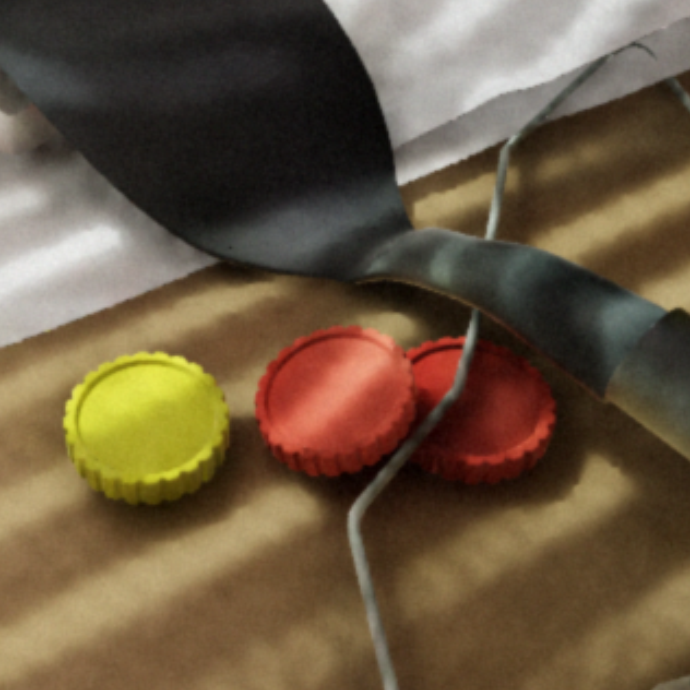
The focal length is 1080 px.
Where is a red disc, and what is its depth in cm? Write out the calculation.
Position in the image: (357, 389)
Endpoints: (262, 438), (410, 364)
Span in the image = √((410 - 262)² + (438 - 364)²) = 165 px
Actual span ≈ 3.2 cm
Distance = focal length · actual span / span in the image = 1080 · 3.2 / 165 = 20.9 cm
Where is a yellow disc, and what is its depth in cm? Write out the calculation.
Position in the image: (153, 411)
Endpoints: (63, 427), (228, 427)
Span in the image = 228 - 63 = 165 px
Actual span ≈ 3.2 cm
Distance = focal length · actual span / span in the image = 1080 · 3.2 / 165 = 20.9 cm
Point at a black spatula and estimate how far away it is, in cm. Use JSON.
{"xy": [136, 51], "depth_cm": 27.6}
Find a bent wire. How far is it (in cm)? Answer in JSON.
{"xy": [381, 649], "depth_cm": 17.8}
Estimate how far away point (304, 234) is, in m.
0.256
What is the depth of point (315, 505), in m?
0.207
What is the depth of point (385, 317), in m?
0.241
